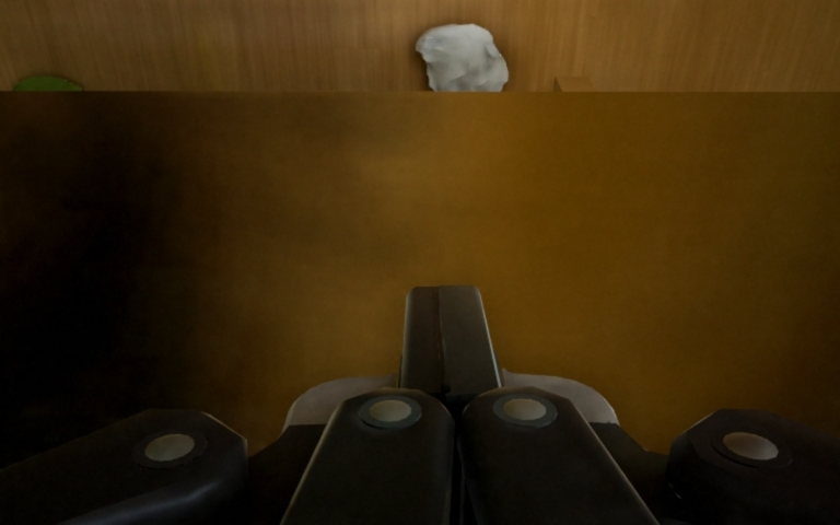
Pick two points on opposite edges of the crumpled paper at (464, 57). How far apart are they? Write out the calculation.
Real span: about 10.0 cm
Edge pixels: (422, 57), (502, 57)
Span in the image = 502 - 422 = 80 px
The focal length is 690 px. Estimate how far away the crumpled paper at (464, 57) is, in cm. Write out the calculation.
Depth = focal length * real span / span in the image = 690 * 10.0 / 80 = 86.2 cm
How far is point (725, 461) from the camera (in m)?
0.056
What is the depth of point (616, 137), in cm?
19.7
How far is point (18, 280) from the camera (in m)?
0.141
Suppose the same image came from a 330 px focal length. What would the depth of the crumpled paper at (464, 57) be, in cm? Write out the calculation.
Depth = focal length * real span / span in the image = 330 * 10.0 / 80 = 41.2 cm
